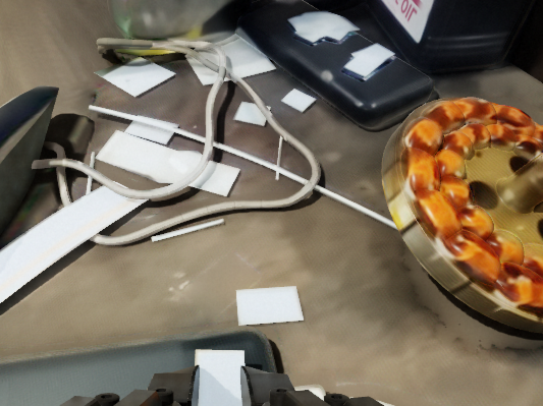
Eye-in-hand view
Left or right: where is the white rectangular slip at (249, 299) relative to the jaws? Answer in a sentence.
With the gripper as reference, the white rectangular slip at (249, 299) sits to the right.

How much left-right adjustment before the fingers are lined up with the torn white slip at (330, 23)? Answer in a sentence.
Taken left-right from the claw, the torn white slip at (330, 23) is located 8.5 centimeters to the right.

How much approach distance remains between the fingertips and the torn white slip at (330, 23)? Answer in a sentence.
Along the tool axis, the torn white slip at (330, 23) sits beyond the tool tip by 17.4 centimeters.

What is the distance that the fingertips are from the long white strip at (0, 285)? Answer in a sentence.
The gap between the jaw tips and the long white strip at (0, 285) is about 11.7 centimeters.

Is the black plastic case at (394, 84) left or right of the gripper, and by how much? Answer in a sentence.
The lateral shift required before the jaws line up with the black plastic case at (394, 84) is 11.7 centimeters to the right.

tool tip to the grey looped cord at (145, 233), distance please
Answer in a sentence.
The straight-line distance between the gripper tips and the grey looped cord at (145, 233) is 9.4 centimeters.

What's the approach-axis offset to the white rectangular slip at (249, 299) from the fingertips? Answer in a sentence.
The forward distance from the fingertips along the gripper's pointing direction to the white rectangular slip at (249, 299) is 4.8 centimeters.

